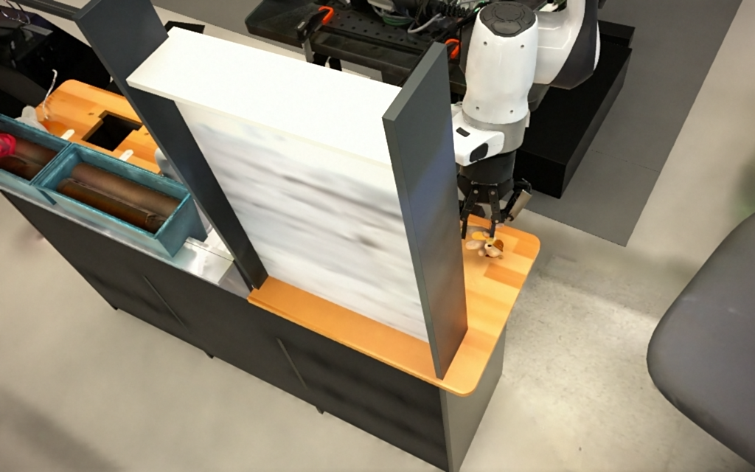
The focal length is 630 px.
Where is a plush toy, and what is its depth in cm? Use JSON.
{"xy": [484, 244], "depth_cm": 100.6}
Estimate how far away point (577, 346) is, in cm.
153.2
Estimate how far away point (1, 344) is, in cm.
174.1
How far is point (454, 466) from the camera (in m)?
1.310
